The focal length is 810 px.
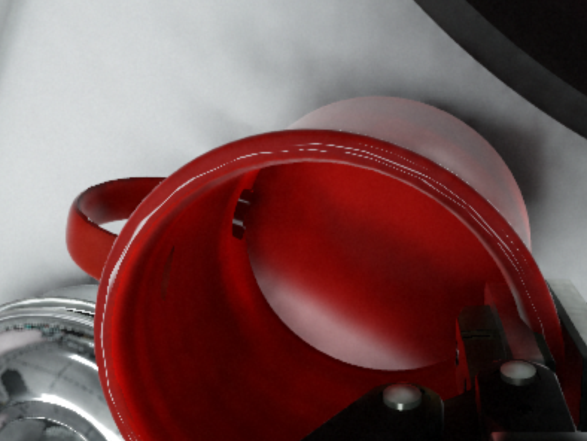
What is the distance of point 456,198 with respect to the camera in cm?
13.5

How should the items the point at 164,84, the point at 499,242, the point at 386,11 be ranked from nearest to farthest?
1. the point at 499,242
2. the point at 386,11
3. the point at 164,84

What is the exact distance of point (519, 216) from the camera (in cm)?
18.4

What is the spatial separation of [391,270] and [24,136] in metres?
0.120

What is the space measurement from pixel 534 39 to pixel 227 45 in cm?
9.4

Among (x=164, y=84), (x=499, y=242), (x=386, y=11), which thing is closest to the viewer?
(x=499, y=242)

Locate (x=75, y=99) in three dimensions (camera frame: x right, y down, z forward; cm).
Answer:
(-6.5, -3.6, 24.4)

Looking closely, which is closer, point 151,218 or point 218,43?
point 151,218

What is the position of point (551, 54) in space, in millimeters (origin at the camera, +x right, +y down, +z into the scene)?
(53, -34, 163)

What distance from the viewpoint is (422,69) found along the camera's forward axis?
21.7cm

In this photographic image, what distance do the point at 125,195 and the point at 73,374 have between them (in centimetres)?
5.8

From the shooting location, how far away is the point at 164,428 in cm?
17.2

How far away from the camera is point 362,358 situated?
0.769 feet

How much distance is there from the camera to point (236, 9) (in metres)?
0.224

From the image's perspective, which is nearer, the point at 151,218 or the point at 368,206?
the point at 151,218

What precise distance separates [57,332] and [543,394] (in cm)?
15.7

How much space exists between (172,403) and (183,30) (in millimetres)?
107

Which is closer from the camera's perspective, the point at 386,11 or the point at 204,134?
the point at 386,11

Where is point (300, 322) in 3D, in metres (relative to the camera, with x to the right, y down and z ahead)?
(0.002, 0.030, 0.237)

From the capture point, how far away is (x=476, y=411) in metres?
0.122

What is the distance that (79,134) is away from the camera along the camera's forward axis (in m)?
0.247

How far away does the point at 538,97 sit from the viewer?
15.6cm

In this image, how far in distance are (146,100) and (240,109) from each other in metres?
0.029
